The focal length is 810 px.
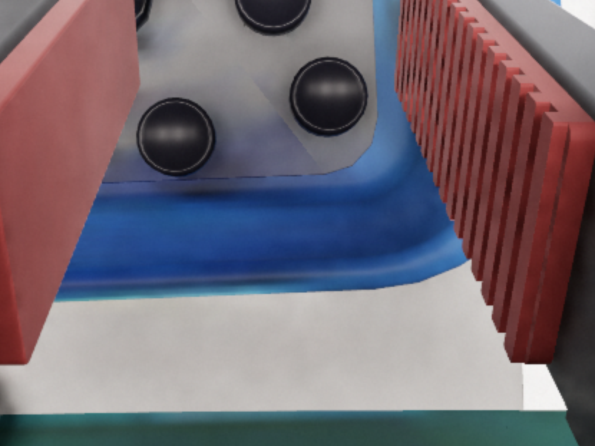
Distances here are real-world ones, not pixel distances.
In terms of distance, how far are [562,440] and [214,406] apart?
0.08 metres

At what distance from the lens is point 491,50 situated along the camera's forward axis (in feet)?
0.24

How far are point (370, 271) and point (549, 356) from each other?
2.89 inches

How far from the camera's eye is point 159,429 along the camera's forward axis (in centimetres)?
17.7

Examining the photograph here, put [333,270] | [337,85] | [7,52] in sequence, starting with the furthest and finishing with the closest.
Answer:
[337,85] → [333,270] → [7,52]

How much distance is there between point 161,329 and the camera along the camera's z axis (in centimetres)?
17.5

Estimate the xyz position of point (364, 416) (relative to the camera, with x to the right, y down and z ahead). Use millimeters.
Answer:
(15, 42, 179)

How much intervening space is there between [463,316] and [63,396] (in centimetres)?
8.8

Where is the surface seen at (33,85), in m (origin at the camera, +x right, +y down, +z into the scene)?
(-0.022, -0.012, 0.067)

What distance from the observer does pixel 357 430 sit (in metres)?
0.18

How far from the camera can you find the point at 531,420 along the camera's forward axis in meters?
0.18

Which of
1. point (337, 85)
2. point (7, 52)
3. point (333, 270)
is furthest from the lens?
point (337, 85)

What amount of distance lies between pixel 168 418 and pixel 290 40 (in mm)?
86

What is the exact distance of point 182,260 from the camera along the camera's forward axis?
141 mm

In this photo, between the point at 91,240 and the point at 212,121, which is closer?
the point at 91,240

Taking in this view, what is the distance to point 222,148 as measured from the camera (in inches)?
6.82

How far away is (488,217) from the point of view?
75 mm

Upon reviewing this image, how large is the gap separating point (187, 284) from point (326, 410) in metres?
0.06

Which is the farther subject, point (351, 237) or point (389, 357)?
point (389, 357)

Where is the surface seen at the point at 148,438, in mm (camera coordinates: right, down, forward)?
(-32, 47, 177)

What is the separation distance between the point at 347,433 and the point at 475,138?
113 millimetres

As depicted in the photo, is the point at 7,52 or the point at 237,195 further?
the point at 237,195

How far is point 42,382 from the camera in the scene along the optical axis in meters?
0.17
